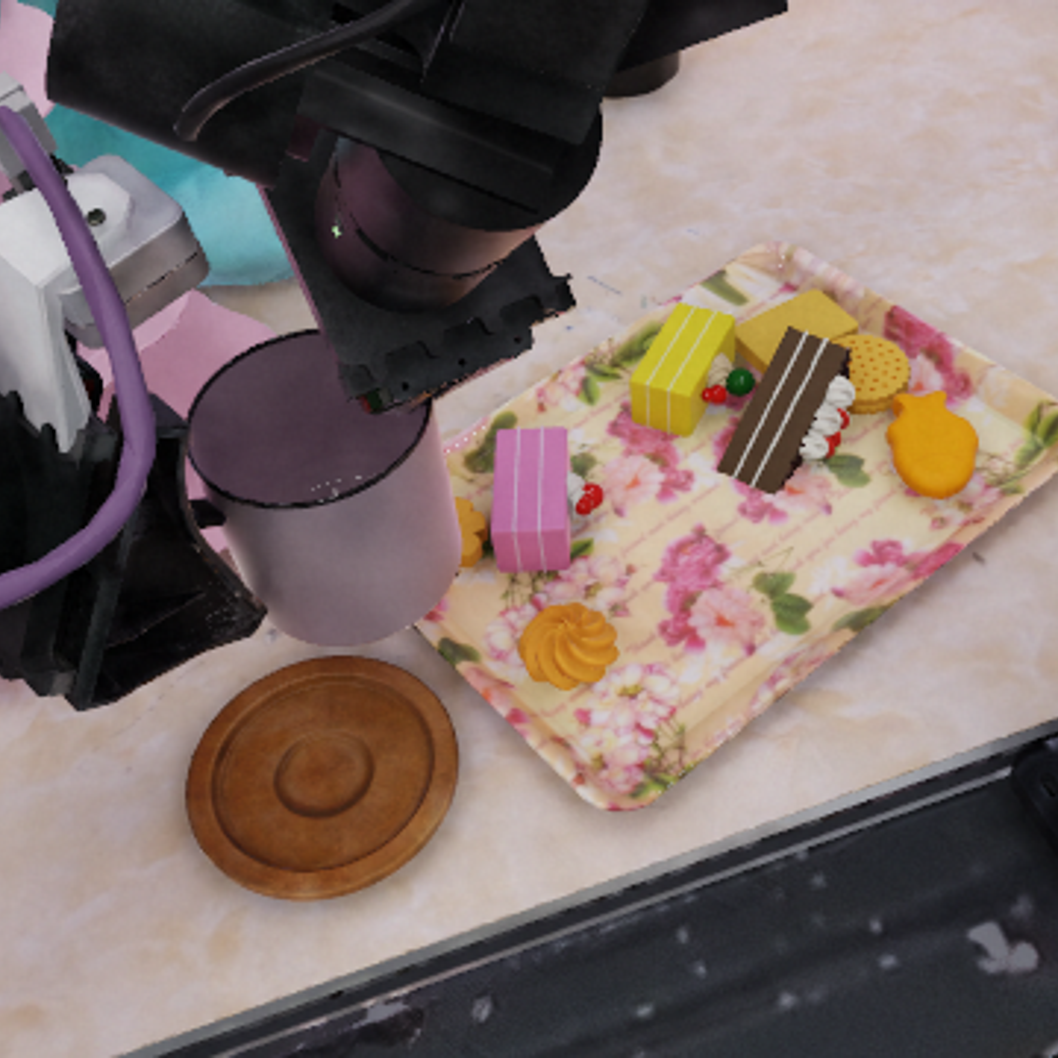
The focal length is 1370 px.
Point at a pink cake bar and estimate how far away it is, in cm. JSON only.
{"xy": [545, 495], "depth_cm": 61.3}
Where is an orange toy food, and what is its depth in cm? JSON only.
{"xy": [918, 436], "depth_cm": 63.8}
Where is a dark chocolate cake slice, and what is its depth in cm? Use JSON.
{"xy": [771, 454], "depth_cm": 64.5}
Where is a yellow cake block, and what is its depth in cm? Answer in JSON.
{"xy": [662, 377], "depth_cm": 65.6}
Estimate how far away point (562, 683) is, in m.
0.578
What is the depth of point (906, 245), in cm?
75.5
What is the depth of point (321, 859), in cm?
53.1
